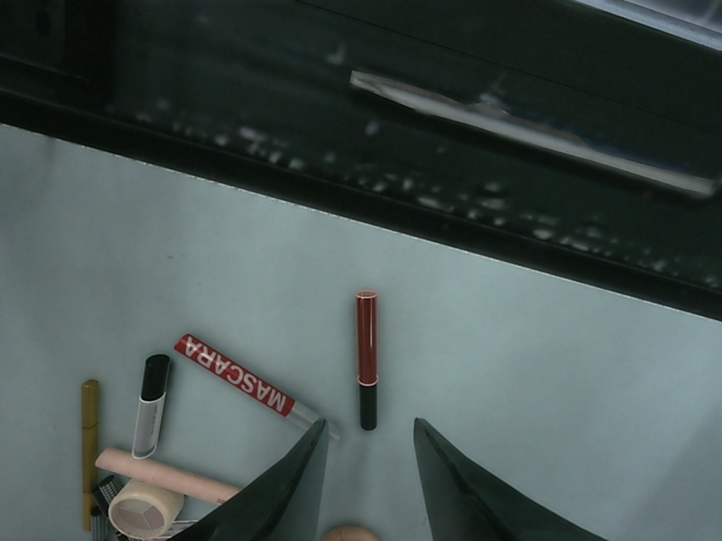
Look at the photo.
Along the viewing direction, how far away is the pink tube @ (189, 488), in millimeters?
Roughly 198 millimeters from the viewpoint.
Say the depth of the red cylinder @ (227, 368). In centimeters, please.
Depth: 17.3 centimeters.
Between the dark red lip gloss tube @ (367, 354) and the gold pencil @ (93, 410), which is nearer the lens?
The dark red lip gloss tube is nearer the lens.
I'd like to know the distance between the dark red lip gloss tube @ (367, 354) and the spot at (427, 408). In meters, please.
Just about 0.075 meters.
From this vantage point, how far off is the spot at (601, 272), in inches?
Looks like 7.3 inches.
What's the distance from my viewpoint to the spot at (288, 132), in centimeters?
I'd estimate 14.9 centimeters.
